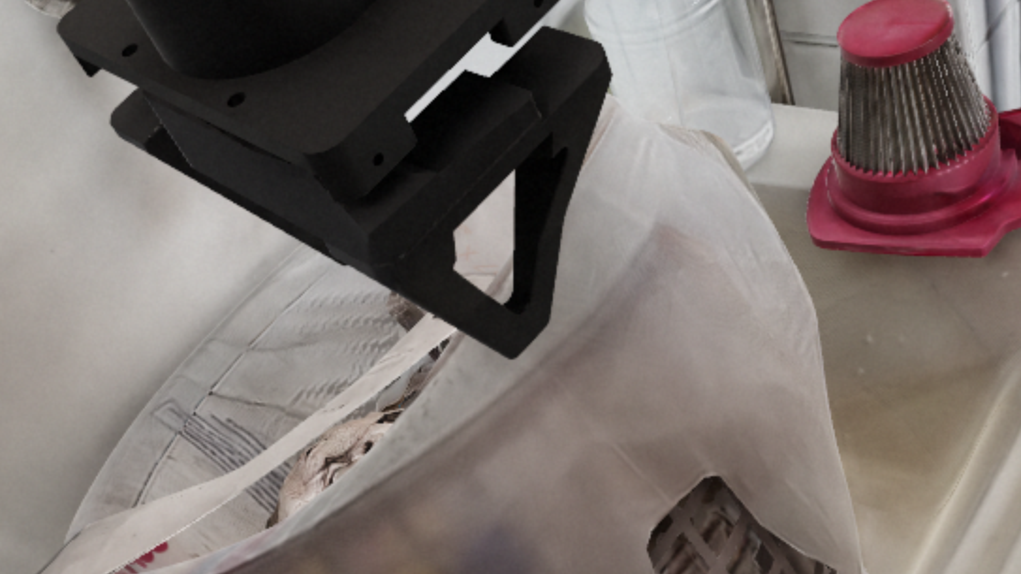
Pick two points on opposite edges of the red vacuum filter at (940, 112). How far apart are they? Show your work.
Actual span ~ 11.4 cm
Edge pixels: (931, 255), (948, 2)
Span in the image = sqrt((948 - 931)**2 + (255 - 2)**2) = 254 px
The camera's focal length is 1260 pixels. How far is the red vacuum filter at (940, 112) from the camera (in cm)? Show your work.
Distance from the camera = focal length * actual span / span in the image = 1260 * 11.4 / 254 = 56.6 cm
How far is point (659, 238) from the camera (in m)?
0.40
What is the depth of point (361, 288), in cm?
57.4
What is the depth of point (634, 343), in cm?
37.7
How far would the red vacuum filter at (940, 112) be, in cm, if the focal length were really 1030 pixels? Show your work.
Distance from the camera = focal length * actual span / span in the image = 1030 * 11.4 / 254 = 46.2 cm
